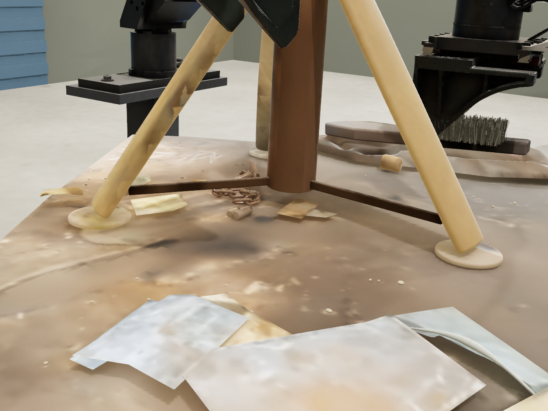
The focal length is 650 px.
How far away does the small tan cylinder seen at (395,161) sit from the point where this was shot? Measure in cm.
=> 58.4
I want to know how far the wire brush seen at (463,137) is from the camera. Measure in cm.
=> 58.8
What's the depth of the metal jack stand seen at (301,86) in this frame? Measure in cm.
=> 44.6
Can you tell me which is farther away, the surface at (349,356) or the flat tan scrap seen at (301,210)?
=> flat tan scrap seen at (301,210)
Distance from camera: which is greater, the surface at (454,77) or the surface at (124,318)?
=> surface at (454,77)
